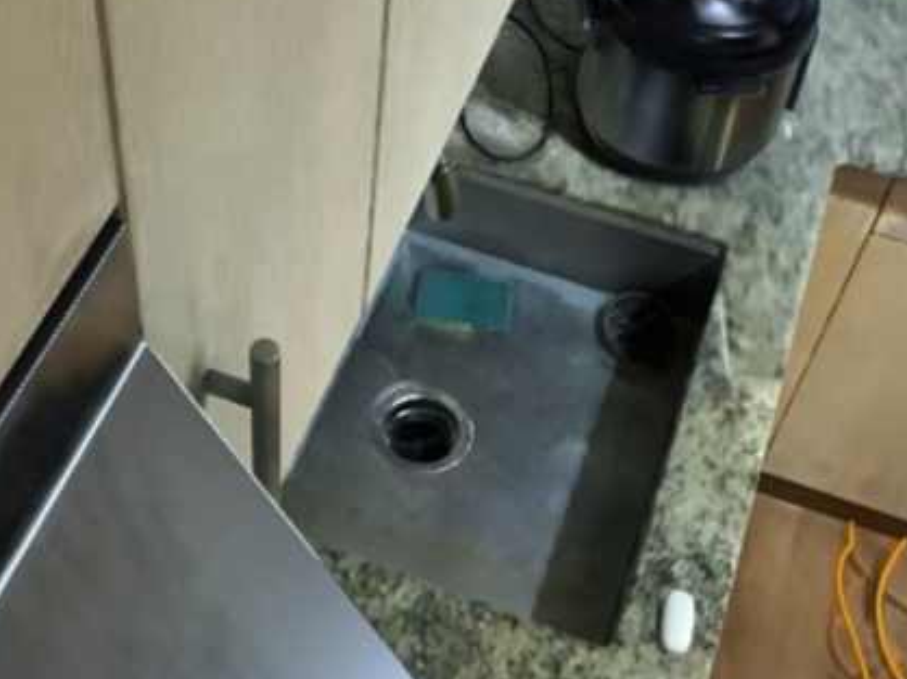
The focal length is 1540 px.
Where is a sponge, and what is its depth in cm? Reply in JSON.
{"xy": [487, 298], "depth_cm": 182.0}
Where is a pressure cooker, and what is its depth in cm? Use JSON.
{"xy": [684, 14], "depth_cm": 162.6}
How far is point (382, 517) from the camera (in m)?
1.649
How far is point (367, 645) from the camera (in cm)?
50.3
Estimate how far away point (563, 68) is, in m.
1.906
